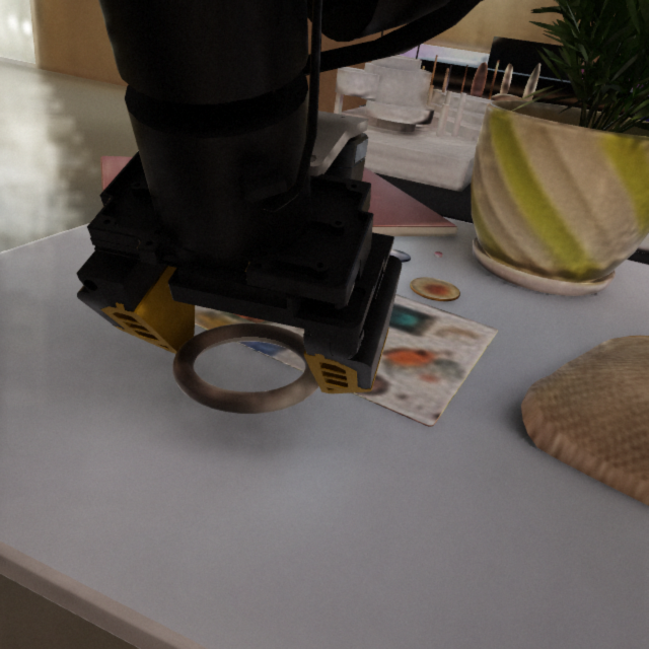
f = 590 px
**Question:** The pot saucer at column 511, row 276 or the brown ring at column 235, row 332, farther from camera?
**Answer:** pot saucer

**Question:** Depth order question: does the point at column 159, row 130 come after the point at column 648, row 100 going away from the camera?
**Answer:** No.

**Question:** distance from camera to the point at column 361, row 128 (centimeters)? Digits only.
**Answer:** 26.5

